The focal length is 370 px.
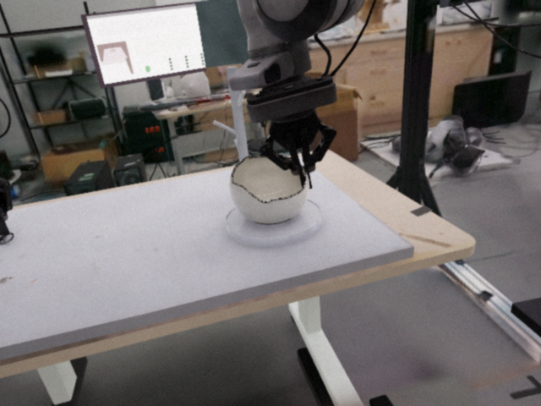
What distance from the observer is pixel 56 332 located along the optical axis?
1.483 feet

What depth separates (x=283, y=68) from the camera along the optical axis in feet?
1.686

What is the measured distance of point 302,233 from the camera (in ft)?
1.958

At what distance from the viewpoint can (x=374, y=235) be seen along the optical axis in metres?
0.594

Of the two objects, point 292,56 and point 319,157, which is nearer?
point 292,56

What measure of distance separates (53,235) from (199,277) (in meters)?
0.367

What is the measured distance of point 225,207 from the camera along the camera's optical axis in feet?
2.457

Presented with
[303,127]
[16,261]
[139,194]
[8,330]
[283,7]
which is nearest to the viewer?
[283,7]

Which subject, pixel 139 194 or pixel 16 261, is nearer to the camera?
pixel 16 261

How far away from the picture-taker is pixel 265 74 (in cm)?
49.5

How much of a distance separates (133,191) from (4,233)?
27.3 cm

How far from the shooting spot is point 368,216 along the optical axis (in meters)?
0.656

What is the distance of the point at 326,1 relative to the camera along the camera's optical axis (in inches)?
15.15

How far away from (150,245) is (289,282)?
0.871 feet

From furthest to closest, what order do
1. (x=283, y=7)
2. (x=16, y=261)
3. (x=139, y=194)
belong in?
1. (x=139, y=194)
2. (x=16, y=261)
3. (x=283, y=7)

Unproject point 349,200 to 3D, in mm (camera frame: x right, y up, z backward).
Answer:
(153, 4, -721)

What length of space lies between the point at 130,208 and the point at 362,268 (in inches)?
20.14

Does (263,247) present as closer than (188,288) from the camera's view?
No

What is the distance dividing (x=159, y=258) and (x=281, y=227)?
0.205 metres

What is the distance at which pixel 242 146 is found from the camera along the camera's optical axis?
74.0 cm

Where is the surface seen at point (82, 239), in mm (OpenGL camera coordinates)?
(-351, -69, -679)

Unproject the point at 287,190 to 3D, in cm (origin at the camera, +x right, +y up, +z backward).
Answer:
(3.3, 2.3, -69.5)

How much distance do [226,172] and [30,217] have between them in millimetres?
459
